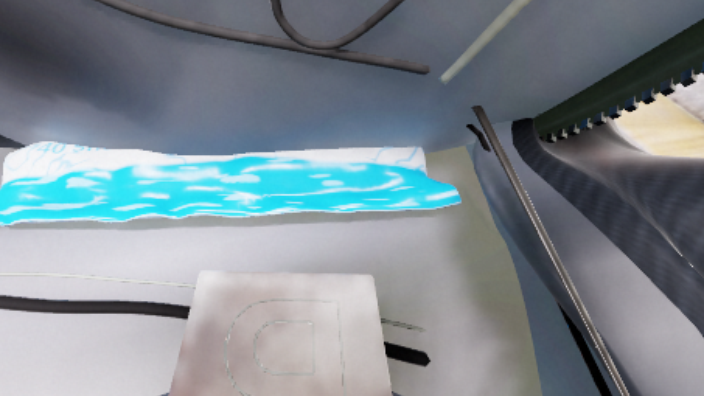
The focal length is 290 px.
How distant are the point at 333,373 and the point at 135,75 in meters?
0.11

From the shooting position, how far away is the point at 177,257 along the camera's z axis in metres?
0.12

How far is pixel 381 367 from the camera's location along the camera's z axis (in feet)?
0.25

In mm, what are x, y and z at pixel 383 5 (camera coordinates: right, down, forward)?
(5, -48, 71)

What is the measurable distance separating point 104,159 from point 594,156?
198 millimetres

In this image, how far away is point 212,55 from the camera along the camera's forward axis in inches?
3.09

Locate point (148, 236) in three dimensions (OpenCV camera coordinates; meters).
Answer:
(-0.102, 0.019, 0.124)

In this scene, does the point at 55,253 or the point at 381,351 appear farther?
the point at 55,253

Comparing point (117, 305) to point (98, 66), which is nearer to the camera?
point (98, 66)

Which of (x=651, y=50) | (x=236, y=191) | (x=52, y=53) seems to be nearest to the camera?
(x=52, y=53)

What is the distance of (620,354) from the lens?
0.283 feet

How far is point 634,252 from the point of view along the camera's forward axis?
0.09m

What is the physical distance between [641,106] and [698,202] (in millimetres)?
586

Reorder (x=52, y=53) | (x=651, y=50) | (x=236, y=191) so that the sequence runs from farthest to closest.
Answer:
(x=236, y=191) → (x=651, y=50) → (x=52, y=53)

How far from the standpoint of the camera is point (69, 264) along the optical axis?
4.04 inches

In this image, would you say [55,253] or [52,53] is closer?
[52,53]

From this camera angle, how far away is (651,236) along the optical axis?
0.09 metres

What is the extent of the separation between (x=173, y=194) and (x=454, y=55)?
0.406 ft

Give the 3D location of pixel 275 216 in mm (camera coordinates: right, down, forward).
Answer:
(-45, 9, 147)

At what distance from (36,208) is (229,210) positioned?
0.09m

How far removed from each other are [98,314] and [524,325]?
0.17 metres

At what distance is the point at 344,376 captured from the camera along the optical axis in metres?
0.07

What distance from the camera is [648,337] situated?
0.284ft
